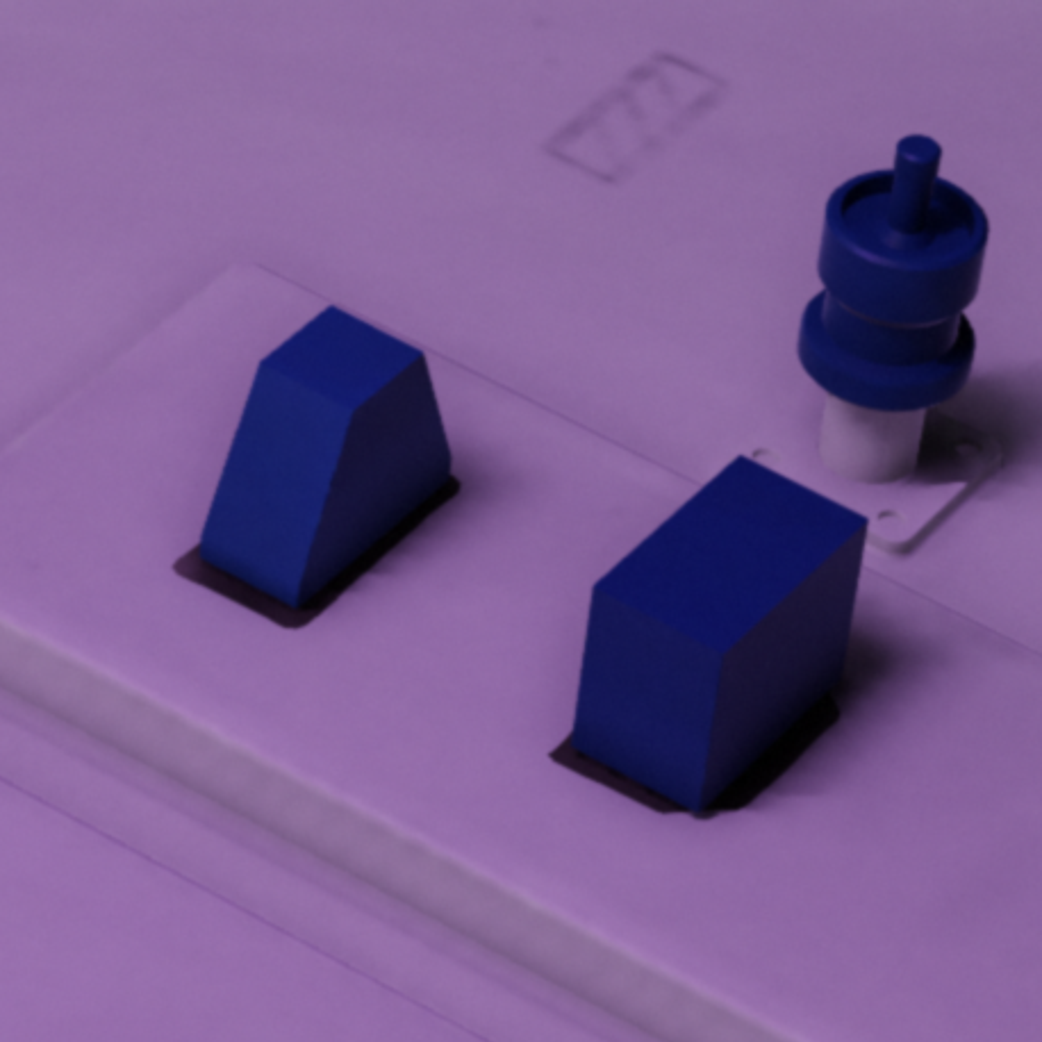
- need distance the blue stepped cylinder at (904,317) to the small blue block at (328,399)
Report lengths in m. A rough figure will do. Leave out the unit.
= 0.05
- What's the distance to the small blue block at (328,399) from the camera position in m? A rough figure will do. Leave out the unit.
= 0.55
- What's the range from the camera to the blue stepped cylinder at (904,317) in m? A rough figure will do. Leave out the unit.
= 0.57
